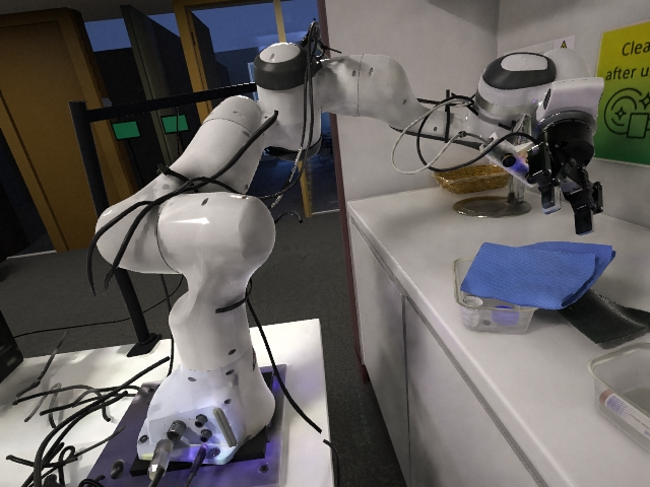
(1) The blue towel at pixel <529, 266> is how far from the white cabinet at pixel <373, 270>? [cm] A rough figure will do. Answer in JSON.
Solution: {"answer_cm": 51}
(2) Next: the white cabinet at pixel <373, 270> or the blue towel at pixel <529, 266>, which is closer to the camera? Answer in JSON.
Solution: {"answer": "blue towel"}
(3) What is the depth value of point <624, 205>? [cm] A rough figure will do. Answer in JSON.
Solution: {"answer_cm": 84}
